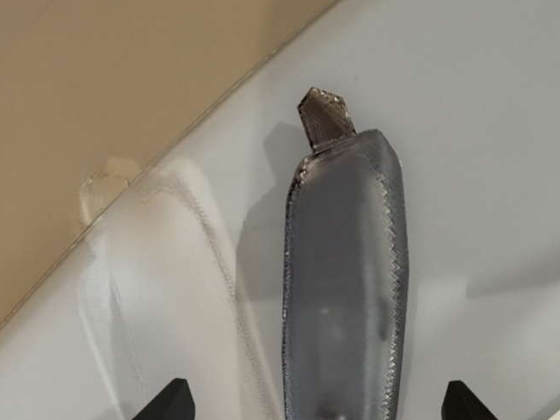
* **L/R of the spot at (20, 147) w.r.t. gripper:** Left.
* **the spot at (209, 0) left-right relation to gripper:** Left.
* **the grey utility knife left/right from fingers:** Right 7 millimeters.
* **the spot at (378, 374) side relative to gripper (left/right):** Right.
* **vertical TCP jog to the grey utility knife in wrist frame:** Up 17 millimeters.
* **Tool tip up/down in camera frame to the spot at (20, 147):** Up.
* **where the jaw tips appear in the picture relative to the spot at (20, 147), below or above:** Below.
